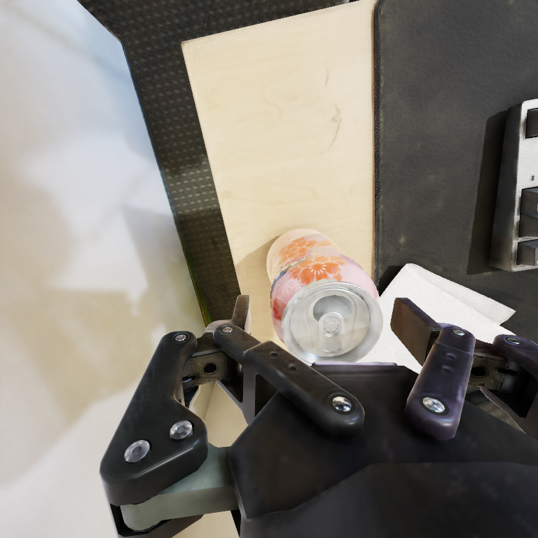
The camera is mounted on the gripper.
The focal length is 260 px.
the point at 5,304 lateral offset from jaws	Left 0.392m
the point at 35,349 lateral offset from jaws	Left 0.377m
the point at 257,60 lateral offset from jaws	Left 0.041m
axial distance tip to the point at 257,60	0.086m
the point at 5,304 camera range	0.359m
